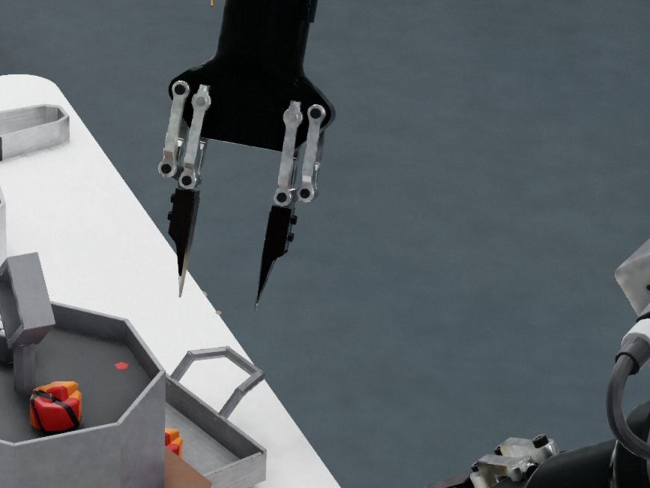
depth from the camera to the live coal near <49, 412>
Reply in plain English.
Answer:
Around 4.4 feet.
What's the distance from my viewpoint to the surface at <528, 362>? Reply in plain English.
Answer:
Looks like 10.1 feet.
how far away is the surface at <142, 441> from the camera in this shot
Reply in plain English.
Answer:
Approximately 4.5 feet.
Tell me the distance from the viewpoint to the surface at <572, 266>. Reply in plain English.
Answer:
It's about 10.7 feet away.
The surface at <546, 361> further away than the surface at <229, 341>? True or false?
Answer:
true
